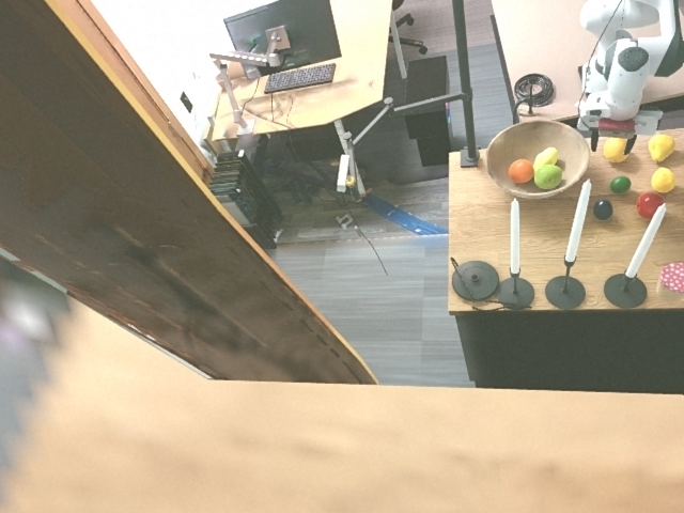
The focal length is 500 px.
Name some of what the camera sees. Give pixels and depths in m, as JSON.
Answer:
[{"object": "orange fruit", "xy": [518, 168], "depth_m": 1.645}, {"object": "keyboard", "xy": [288, 82], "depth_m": 2.618}, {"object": "tall dark candle holder", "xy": [560, 293], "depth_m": 1.476}, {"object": "white candle", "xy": [640, 252], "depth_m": 1.241}, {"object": "yellow fruit", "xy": [662, 175], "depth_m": 1.513}]

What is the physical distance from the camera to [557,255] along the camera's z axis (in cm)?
154.8

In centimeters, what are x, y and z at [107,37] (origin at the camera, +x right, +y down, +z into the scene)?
(-94.5, -88.0, 200.5)

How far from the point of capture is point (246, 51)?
7.831 feet

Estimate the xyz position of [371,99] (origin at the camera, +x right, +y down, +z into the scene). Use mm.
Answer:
(142, -755, 2400)

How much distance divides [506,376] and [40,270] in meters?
1.77

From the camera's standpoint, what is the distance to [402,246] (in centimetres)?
271.2

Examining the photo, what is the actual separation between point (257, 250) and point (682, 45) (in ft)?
3.97

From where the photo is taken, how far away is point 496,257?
160.4 centimetres

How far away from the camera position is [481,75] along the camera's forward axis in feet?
10.51

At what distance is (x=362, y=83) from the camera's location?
97.53 inches

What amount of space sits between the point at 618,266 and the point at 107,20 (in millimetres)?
2126

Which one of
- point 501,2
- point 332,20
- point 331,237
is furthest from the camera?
point 331,237

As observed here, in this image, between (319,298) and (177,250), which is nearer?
(177,250)

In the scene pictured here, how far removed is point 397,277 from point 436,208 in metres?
0.47

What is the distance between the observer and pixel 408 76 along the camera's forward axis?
8.287 feet

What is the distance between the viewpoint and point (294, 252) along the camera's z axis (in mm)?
2897

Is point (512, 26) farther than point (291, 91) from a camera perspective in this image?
No
